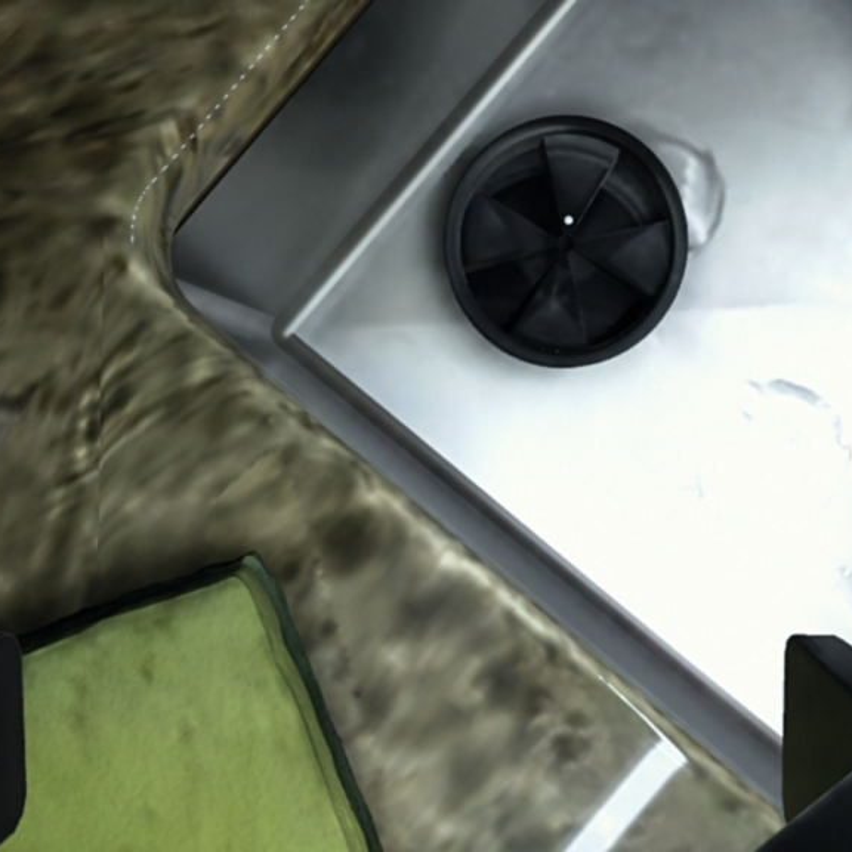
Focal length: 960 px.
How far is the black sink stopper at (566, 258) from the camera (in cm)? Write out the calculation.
Real size ≈ 8.6 cm
Edges: (566, 115), (566, 368)
Size in the image = 368 − 115 = 253 px
Depth = focal length × real size / size in the image = 960 × 8.6 / 253 = 32.6 cm
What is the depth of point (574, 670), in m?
0.193
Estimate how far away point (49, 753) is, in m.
0.171
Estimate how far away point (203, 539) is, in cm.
19.0
